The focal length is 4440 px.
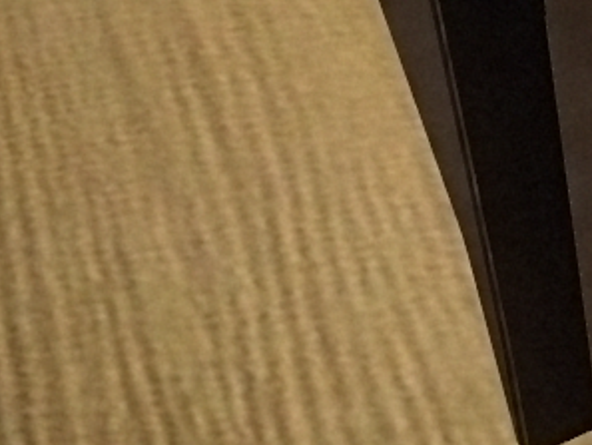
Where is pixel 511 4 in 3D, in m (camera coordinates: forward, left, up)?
(0.502, -0.024, 0.025)

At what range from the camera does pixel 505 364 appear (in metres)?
0.520

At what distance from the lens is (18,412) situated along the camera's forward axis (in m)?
0.642

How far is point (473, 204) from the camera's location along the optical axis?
51.0 centimetres

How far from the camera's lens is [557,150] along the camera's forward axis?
511mm

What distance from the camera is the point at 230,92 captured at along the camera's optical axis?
731 mm

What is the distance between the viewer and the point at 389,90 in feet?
2.387

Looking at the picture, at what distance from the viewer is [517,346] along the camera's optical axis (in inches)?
20.40

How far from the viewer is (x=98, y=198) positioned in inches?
27.56

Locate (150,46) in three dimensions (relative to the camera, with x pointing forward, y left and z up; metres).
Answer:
(0.748, 0.024, 0.030)

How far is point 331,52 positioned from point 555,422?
0.224 meters

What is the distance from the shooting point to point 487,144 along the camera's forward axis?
0.507 m

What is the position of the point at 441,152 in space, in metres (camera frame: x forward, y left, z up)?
(0.513, -0.017, 0.008)
